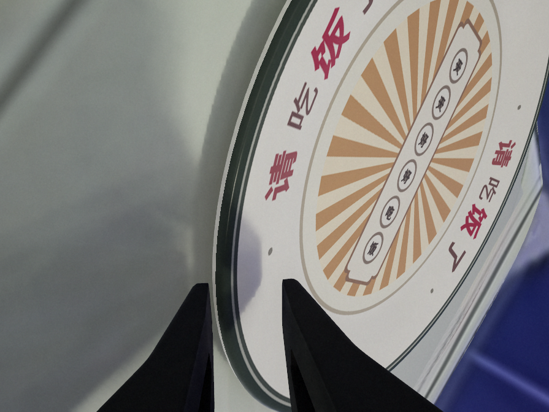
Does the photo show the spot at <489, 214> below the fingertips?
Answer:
No.
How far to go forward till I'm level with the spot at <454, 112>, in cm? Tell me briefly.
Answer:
Approx. 8 cm.
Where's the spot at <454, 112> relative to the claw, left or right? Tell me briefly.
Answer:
Right.
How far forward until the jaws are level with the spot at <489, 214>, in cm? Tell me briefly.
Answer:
The spot at <489, 214>: 10 cm.
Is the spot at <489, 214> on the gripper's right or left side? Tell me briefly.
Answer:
Going by the photo, right.
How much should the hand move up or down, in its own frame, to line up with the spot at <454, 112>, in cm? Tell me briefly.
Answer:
The spot at <454, 112> is 1 cm up.
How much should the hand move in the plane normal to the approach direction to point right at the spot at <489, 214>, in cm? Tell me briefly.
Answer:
You'd move 11 cm right and 5 cm down.
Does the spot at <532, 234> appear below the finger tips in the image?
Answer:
No.
